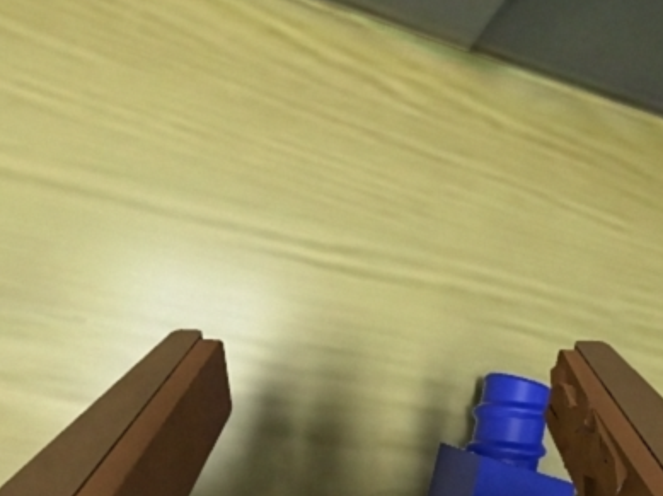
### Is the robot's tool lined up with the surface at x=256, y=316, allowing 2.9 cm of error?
no

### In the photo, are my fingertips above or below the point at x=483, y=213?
In the photo, the fingertips are below the point at x=483, y=213.

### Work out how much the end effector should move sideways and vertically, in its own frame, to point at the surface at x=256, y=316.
Shift 4.2 cm left and 2.9 cm down.

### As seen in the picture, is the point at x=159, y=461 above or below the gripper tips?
The point at x=159, y=461 appears below the gripper tips in the picture.

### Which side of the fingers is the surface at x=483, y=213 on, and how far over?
Probably 3.5 cm right.

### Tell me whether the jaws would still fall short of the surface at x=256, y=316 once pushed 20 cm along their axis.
no

